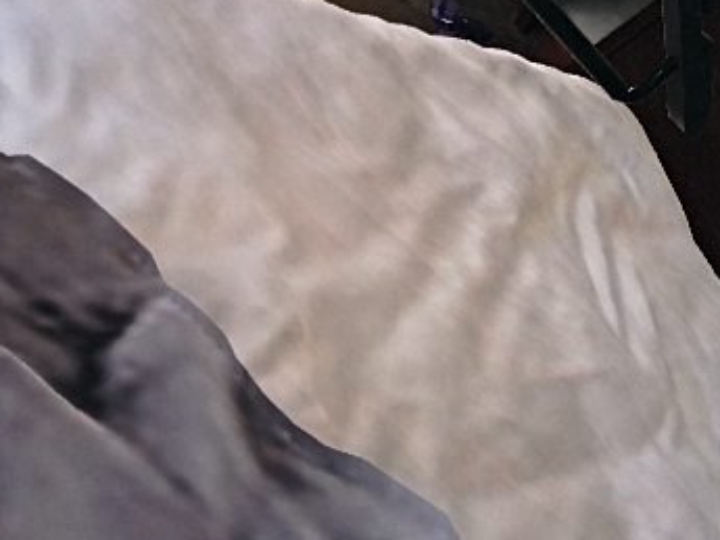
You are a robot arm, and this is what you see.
the point at (145, 461) z distance from camera (inches) ... 22.2
camera-to-point at (293, 26) distance (inches) ... 43.8
distance from camera to the point at (82, 313) (inches) ... 24.4
estimated depth of the point at (585, 499) (inches) ... 42.1
the point at (11, 436) z-depth (inches) ... 18.6
camera-to-point at (176, 59) distance (inches) ... 36.4
the point at (140, 67) depth (inches) ... 34.8
